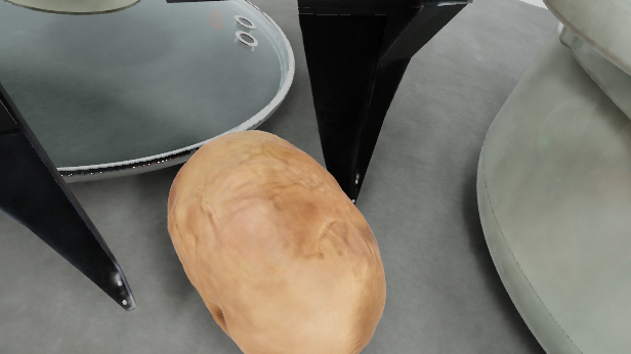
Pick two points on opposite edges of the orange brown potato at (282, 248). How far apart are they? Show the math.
Actual size: about 5.3 cm
Endpoints: (207, 306), (349, 198)
Size in pixels = sqrt((349 - 207)^2 + (306 - 198)^2) = 178 px
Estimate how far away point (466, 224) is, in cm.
20.3
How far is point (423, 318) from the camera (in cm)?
15.9
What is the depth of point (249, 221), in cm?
10.1
